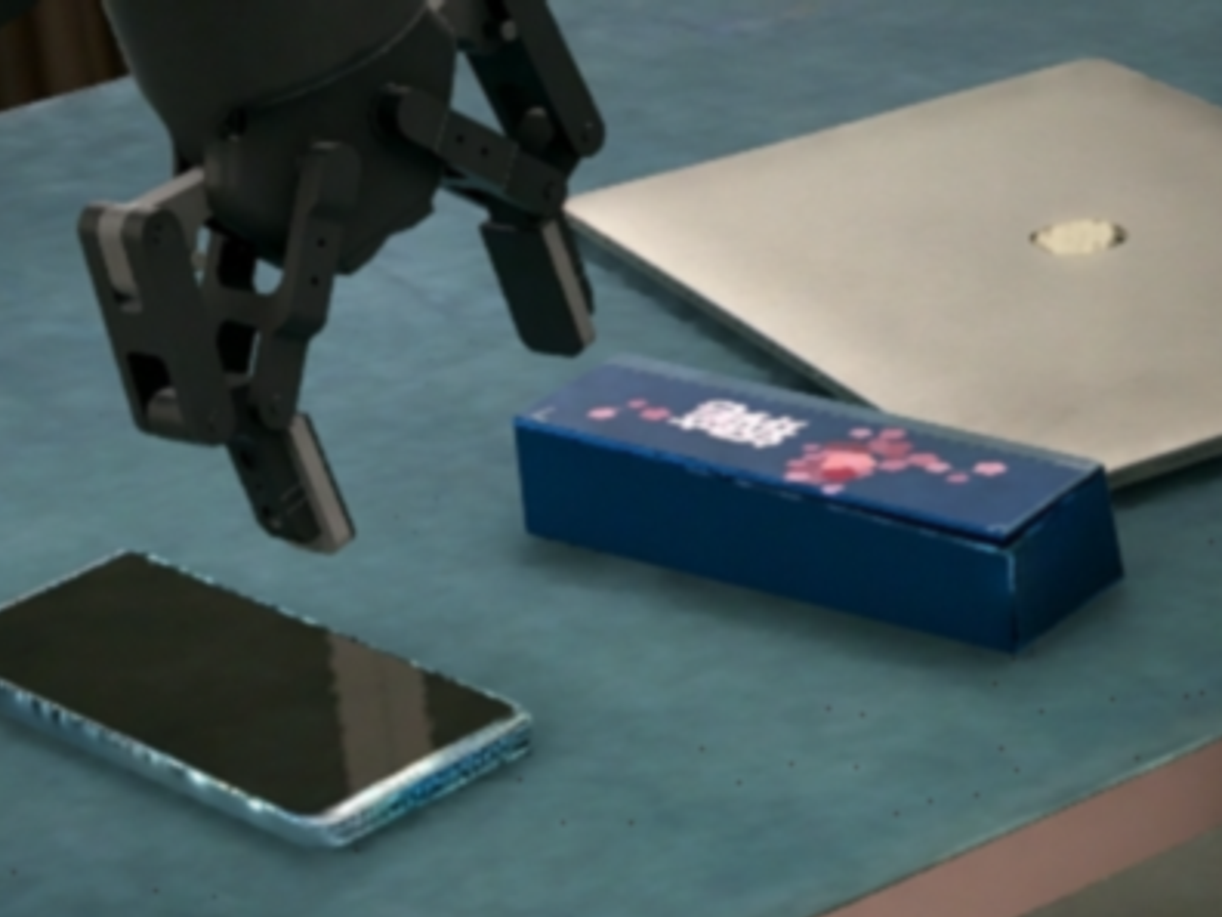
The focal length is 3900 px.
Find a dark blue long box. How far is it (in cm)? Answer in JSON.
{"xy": [921, 544], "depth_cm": 98.4}
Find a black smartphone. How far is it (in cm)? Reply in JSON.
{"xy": [118, 646], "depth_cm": 102.3}
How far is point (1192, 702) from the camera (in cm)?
94.9
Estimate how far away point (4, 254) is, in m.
1.35
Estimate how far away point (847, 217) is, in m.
1.25
